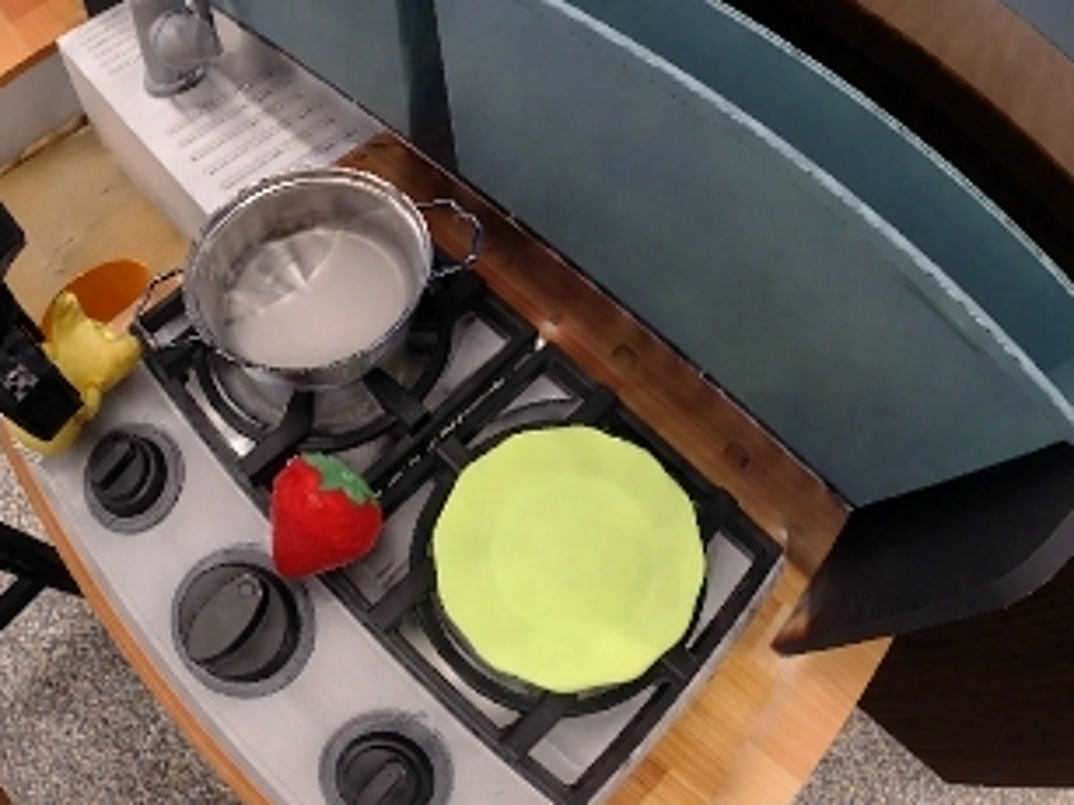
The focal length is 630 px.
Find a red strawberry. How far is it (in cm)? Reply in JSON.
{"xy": [330, 526], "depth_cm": 19.0}
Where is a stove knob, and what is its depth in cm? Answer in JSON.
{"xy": [390, 761], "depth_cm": 17.9}
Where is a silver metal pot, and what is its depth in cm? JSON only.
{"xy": [257, 271], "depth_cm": 26.0}
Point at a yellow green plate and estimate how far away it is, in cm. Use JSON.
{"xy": [578, 558], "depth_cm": 21.4}
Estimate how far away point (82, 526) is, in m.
0.219
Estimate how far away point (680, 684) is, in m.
0.207
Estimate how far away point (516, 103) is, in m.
0.210
